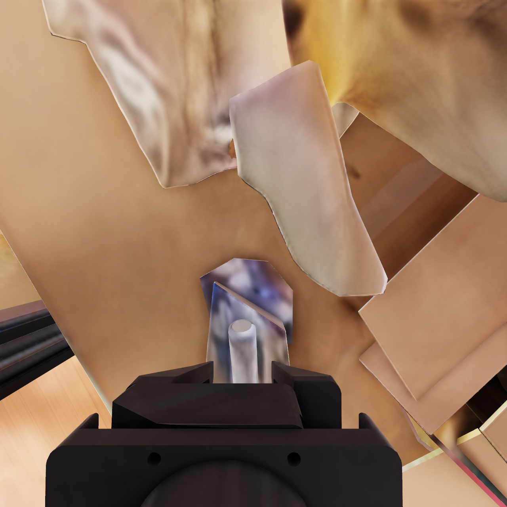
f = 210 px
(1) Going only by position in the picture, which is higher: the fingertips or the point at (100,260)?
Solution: the point at (100,260)
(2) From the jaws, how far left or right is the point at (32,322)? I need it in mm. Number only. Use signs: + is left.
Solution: +314
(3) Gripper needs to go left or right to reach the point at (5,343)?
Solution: left
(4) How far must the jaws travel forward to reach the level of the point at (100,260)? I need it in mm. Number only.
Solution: 45
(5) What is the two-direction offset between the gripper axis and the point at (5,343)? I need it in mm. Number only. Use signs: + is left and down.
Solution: [+327, +30]
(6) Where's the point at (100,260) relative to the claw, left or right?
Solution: left
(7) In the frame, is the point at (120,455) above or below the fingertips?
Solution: below
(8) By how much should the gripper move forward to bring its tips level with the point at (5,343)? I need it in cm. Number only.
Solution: 12.2
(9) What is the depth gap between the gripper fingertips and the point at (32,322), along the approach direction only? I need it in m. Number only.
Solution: 0.143
